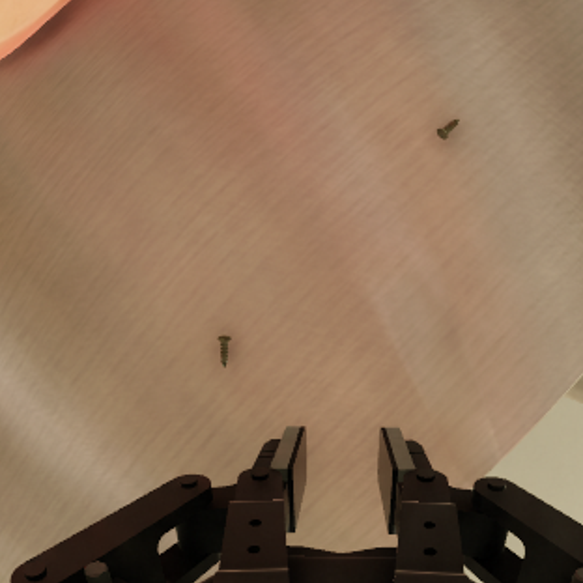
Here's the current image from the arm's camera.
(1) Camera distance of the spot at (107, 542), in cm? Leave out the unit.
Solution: 7.6
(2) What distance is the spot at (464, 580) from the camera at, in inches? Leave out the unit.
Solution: 2.1
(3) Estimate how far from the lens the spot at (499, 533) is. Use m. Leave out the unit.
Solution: 0.089
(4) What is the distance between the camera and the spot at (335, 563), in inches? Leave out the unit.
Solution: 2.8
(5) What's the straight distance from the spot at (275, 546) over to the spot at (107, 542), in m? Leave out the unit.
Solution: 0.038
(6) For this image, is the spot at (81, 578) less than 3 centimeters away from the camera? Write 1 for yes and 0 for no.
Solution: 0
